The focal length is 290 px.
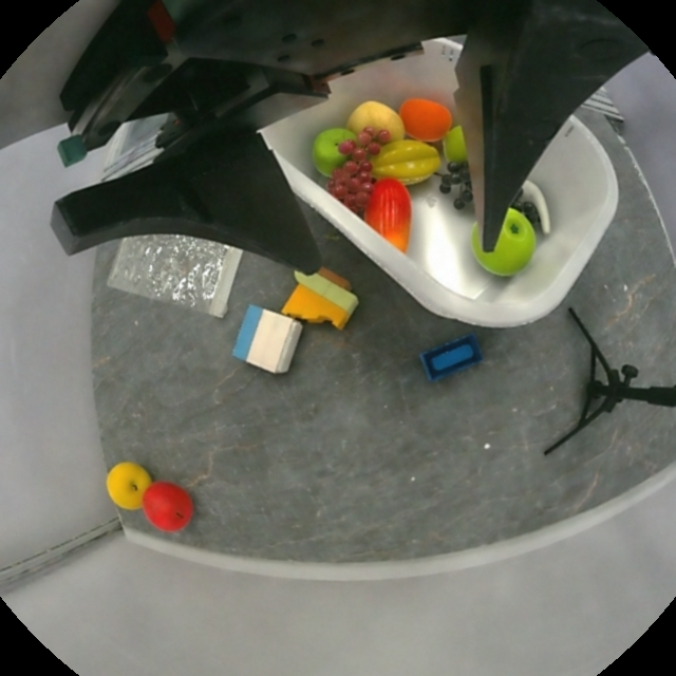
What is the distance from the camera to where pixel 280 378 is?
351 millimetres

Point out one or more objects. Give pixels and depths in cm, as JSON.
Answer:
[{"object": "black tripod", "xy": [663, 394], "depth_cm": 14.7}, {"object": "blue brick", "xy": [448, 364], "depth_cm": 29.9}, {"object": "red apple", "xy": [157, 505], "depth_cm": 29.4}, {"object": "yellow apple", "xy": [129, 482], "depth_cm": 31.9}, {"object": "amber brick", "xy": [306, 300], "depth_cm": 32.1}, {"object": "orange", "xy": [428, 126], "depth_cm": 29.1}]

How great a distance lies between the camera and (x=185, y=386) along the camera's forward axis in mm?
372

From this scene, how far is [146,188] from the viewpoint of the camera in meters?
0.065

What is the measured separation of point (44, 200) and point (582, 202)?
2.836 feet

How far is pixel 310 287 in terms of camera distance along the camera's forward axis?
0.322m

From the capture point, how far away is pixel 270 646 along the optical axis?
0.191 meters

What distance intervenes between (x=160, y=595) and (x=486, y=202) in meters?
0.546

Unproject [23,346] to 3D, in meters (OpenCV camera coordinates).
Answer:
(-0.547, 0.016, 0.298)

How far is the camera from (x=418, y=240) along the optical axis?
336 mm

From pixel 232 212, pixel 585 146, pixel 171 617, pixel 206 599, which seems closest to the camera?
pixel 232 212

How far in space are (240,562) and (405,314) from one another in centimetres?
43.9

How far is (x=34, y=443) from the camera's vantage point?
28.6 cm

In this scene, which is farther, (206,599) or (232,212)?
(206,599)

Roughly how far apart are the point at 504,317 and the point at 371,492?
26.0cm

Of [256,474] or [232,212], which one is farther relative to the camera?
[256,474]

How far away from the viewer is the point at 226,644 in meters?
0.185

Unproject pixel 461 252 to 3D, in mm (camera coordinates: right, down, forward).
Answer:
(150, -104, 327)
